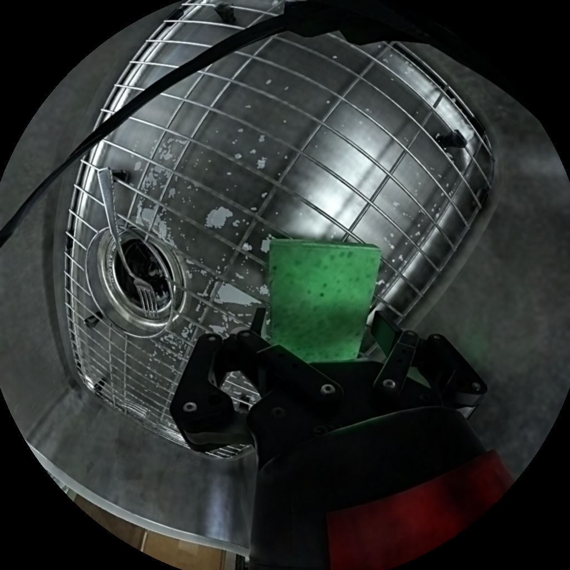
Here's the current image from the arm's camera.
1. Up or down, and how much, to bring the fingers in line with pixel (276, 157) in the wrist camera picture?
Up 5.0 inches.
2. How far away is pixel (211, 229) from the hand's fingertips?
4.6 inches.
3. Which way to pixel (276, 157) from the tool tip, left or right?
Left.
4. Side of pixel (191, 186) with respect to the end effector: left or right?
Left.
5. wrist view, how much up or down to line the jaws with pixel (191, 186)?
Up 4.2 inches.
